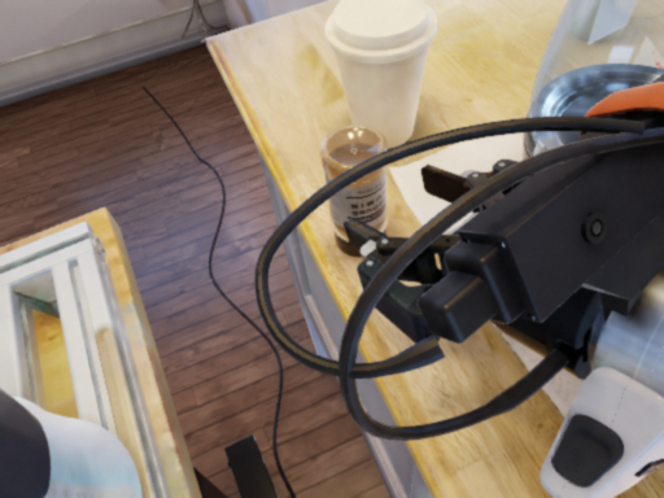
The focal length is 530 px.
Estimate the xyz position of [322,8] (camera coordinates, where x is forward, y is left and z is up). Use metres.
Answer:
(0.649, 0.012, 0.297)

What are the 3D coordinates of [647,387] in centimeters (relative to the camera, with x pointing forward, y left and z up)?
(20.3, -12.2, -5.3)

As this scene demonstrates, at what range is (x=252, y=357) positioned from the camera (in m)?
1.33

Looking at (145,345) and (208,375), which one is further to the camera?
(208,375)

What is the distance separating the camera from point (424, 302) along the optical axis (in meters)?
0.17

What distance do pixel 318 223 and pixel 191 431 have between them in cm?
95.7

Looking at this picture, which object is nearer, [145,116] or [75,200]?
[75,200]

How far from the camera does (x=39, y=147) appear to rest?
1.90 metres

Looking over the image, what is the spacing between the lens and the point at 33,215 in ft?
5.56

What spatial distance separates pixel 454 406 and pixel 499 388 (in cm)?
3.3

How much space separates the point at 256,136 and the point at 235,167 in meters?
1.26

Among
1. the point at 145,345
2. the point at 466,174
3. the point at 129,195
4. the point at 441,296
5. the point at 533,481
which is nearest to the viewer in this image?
the point at 441,296

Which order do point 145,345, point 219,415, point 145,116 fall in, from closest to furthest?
point 145,345 → point 219,415 → point 145,116

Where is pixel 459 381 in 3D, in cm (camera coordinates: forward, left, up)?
(35.2, -8.6, -8.9)

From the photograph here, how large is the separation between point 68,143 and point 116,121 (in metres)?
0.18

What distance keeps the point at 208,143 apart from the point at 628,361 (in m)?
1.76

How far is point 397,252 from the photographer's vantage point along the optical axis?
156 mm

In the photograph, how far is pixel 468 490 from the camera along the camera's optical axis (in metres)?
0.31

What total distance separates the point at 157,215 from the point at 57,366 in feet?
4.14

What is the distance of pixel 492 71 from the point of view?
545mm

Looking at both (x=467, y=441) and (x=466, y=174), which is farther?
(x=466, y=174)

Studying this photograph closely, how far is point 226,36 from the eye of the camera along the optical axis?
630 mm

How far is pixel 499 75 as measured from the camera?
0.54 meters
